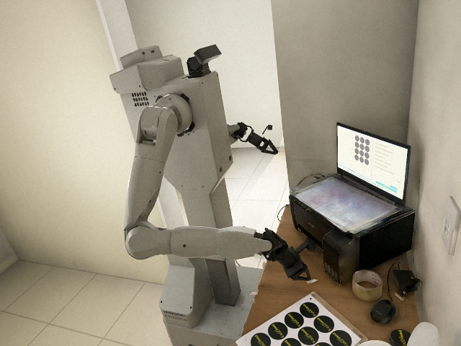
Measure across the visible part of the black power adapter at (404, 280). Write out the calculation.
True size: about 7.0 cm
Edge pixels: (396, 285), (414, 274)
Size in the image = sqrt((414 - 396)^2 + (285 - 274)^2) = 21 px
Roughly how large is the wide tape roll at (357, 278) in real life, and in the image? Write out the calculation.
True size: about 10.2 cm
Edge pixels: (366, 300), (368, 269)
Size in the image = sqrt((368 - 366)^2 + (300 - 269)^2) = 31 px
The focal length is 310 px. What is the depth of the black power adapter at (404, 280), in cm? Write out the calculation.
Depth = focal length * true size / size in the image = 310 * 7.0 / 21 = 103.3 cm
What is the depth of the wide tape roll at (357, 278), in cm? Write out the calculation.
Depth = focal length * true size / size in the image = 310 * 10.2 / 31 = 102.0 cm
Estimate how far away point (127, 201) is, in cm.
107.4
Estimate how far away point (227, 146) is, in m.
1.40
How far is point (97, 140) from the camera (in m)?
1.86
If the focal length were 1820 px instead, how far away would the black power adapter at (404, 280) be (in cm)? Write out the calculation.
Depth = focal length * true size / size in the image = 1820 * 7.0 / 21 = 606.7 cm
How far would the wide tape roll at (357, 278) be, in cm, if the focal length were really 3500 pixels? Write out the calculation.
Depth = focal length * true size / size in the image = 3500 * 10.2 / 31 = 1151.6 cm
